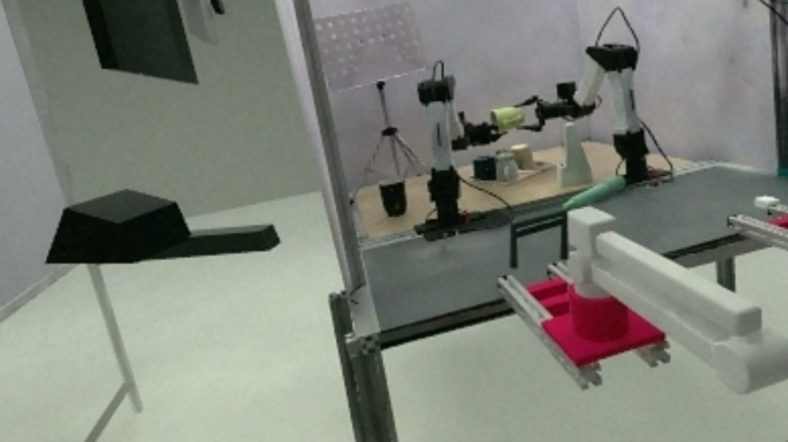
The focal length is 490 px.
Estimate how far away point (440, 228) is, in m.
1.333
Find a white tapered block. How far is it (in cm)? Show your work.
Position in the image: (582, 175)
Edge pixels: (575, 130), (575, 186)
Size in the image = 186 - 130 = 56 px
Physical size ≈ 18.0 cm
Depth = focal length · physical size / size in the image = 490 · 18.0 / 56 = 157.5 cm
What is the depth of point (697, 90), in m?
1.612
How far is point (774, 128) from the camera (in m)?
1.363
